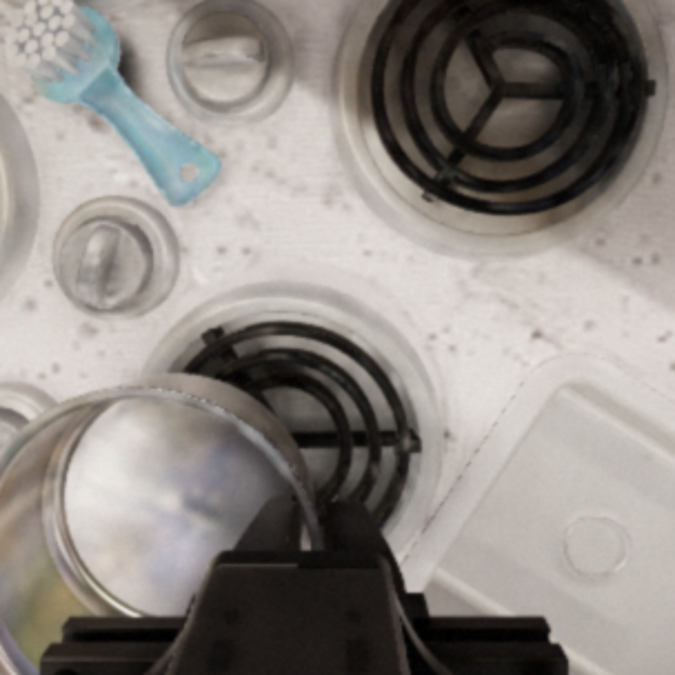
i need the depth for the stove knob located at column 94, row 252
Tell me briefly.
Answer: 16 cm, roughly.
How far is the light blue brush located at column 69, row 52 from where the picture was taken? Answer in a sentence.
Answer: The depth is 13 cm.
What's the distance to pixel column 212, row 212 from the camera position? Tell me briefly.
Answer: Approximately 17 cm.
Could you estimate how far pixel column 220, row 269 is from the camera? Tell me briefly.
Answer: 18 cm from the camera.
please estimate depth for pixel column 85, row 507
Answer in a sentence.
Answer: The camera is 16 cm from pixel column 85, row 507.
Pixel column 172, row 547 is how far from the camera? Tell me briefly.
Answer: Roughly 16 cm.
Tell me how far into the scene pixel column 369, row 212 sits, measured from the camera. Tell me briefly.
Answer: Looks like 17 cm.
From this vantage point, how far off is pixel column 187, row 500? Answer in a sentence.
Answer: The camera is 15 cm from pixel column 187, row 500.
